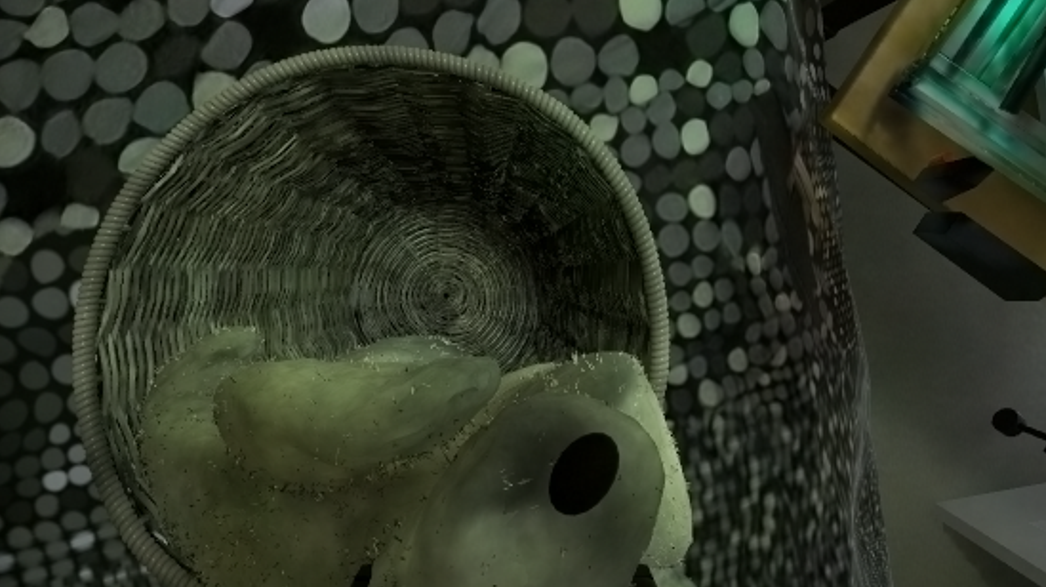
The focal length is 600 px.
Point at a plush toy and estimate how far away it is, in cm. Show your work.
Location: (437, 473)
Edge pixels: (173, 536), (683, 558)
Apparent span = √((683 − 173)² + (558 − 536)²) = 510 px
Physical span ≈ 14.4 cm
Distance from the camera = focal length × physical span / apparent span = 600 × 14.4 / 510 = 16.9 cm
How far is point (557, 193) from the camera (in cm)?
37.6
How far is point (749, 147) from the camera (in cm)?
57.6
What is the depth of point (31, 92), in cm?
51.0
